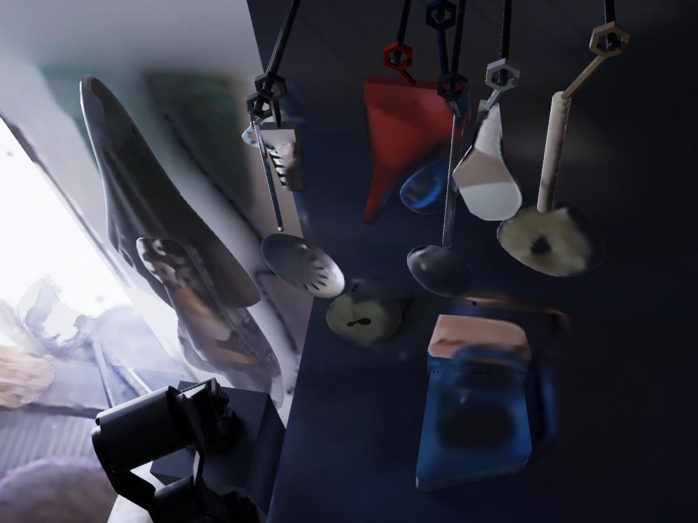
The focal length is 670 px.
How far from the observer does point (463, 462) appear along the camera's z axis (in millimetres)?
880

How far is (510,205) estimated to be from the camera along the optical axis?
2.031ft

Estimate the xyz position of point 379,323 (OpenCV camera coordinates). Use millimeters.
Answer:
(46, 94, 1000)

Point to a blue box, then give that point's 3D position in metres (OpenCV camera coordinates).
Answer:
(459,447), at (0.147, 0.249, 0.891)

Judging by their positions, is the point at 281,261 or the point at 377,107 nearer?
the point at 377,107

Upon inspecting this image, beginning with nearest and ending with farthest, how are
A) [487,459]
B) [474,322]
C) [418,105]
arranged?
[418,105], [487,459], [474,322]

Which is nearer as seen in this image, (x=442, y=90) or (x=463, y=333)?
(x=442, y=90)

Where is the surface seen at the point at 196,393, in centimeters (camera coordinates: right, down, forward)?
(-18.5, 16.1, 81.0)

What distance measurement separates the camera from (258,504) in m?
0.998

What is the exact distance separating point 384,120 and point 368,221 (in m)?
0.172

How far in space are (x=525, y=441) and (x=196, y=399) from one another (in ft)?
1.425

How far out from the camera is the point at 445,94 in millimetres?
554

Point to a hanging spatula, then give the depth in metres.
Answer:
(483,182), 0.604 metres

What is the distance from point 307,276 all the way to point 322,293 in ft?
0.130

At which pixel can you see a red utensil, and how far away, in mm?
(403,140), 645 mm

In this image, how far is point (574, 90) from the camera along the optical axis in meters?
0.503

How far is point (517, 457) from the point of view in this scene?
2.877 ft

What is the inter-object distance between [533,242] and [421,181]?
0.431ft

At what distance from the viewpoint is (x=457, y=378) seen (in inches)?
37.20

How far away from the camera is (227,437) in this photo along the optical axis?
92.9 cm

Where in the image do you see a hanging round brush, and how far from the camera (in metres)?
(540, 241), 0.662 metres
